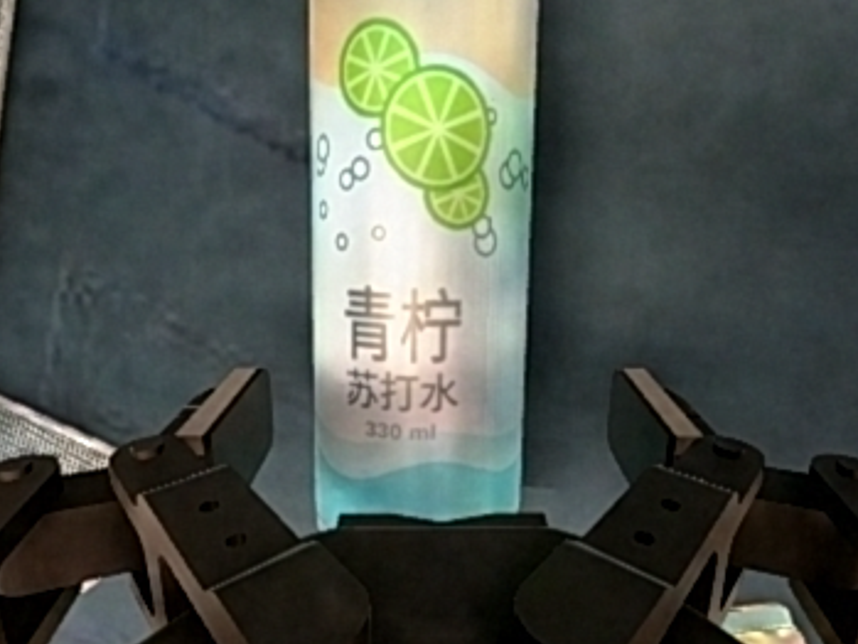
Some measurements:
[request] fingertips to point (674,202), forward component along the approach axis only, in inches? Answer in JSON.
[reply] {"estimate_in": 1}
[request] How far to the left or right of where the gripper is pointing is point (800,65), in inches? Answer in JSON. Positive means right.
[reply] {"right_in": 4}
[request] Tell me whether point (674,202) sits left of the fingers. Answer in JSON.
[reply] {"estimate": false}
